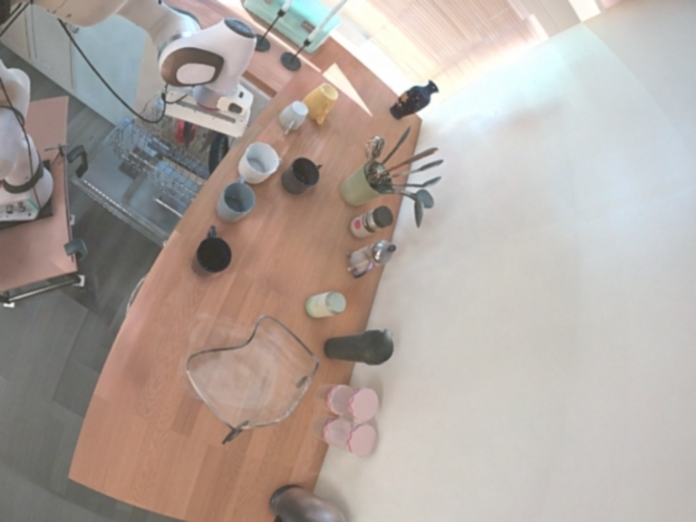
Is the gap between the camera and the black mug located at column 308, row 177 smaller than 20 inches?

no

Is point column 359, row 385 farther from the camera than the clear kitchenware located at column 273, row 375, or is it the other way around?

Probably point column 359, row 385.

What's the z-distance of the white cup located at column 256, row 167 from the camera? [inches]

It's roughly 34.9 inches from the lens.

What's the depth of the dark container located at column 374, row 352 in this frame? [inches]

The depth is 28.7 inches.

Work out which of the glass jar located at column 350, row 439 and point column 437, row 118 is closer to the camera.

Looks like the glass jar located at column 350, row 439.

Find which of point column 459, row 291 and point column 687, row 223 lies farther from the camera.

Point column 459, row 291 is farther.

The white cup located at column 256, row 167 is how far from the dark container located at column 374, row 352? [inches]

Looks like 24.6 inches.

